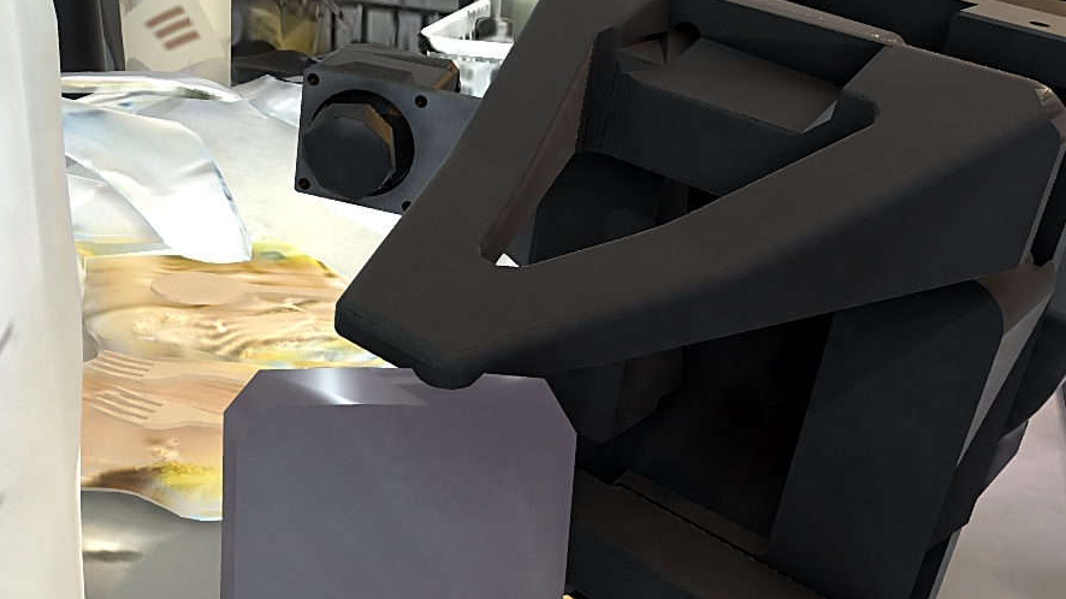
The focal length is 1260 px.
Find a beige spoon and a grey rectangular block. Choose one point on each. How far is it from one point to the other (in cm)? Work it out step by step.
Beige spoon: at (208, 292), depth ≈ 59.9 cm
Grey rectangular block: at (392, 481), depth ≈ 11.4 cm
Difference across the image ≈ 9.9 cm
Depth difference = 59.9 − 11.4 = 48.5 cm
Straight-line distance = √(difference across the image² + depth difference²) = √(9.9² + 48.5²) = 49.5 cm
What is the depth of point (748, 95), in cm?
15.3
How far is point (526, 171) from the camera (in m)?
0.137
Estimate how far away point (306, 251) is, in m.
0.665
